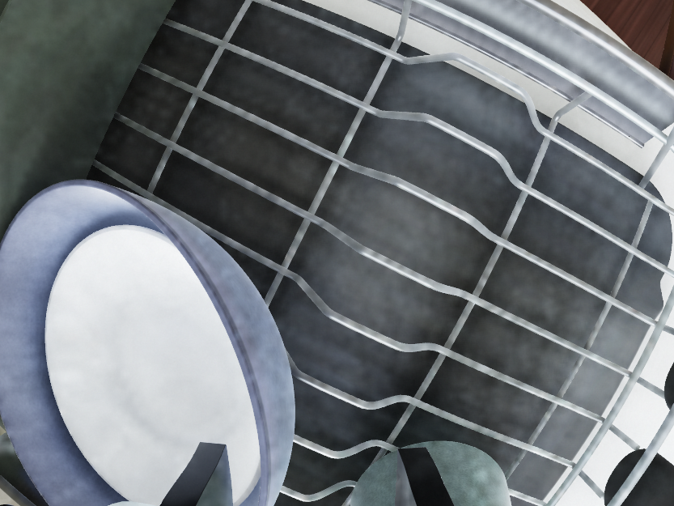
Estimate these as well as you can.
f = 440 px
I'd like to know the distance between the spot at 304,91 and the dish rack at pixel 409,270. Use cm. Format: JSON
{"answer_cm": 12.2}

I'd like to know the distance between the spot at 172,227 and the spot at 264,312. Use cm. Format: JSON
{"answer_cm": 4.4}

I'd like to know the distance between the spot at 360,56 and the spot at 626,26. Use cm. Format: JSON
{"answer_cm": 135.9}

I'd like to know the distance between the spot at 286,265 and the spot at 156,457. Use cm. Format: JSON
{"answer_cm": 12.2}

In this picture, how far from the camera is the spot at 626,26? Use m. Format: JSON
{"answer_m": 1.036}

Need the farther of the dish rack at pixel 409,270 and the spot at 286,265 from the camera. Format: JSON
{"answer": "spot at 286,265"}

